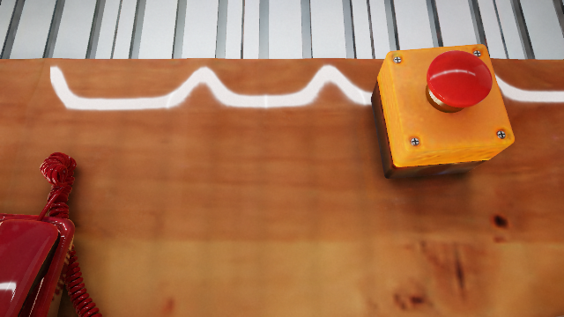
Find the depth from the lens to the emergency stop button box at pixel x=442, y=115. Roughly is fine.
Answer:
10 in.
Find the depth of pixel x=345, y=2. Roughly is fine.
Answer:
15 in.
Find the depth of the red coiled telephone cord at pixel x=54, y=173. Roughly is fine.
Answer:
11 in.
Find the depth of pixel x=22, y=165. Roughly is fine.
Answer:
13 in.
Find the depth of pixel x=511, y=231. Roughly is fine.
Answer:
12 in.
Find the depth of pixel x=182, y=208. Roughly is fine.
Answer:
12 in.
